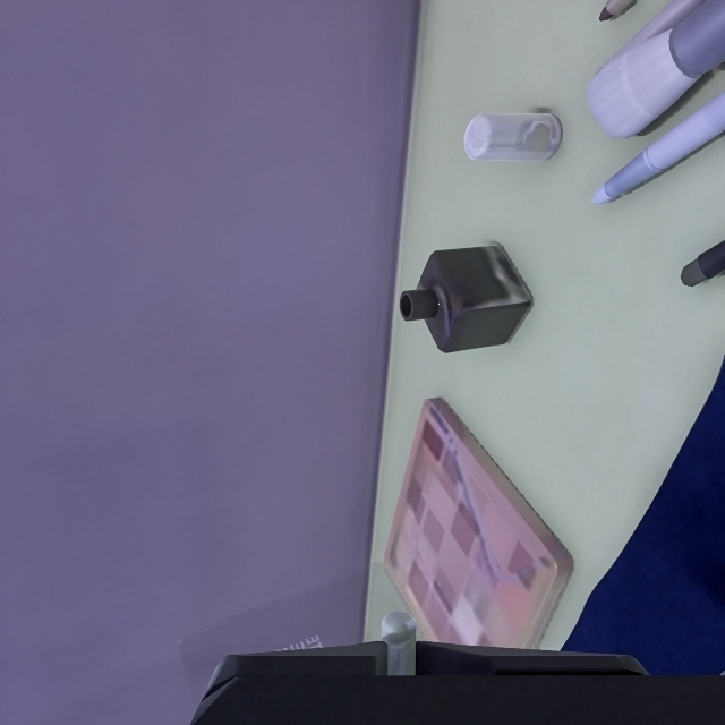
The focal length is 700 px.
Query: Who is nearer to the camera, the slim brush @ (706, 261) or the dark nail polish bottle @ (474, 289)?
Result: the slim brush
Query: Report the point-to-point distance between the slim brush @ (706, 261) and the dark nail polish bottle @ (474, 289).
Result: roughly 3.4 inches
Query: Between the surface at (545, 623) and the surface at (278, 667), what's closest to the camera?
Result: the surface at (278, 667)
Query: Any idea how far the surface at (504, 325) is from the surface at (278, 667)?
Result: roughly 7.9 inches
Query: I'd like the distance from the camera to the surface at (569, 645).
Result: roughly 9.8 inches
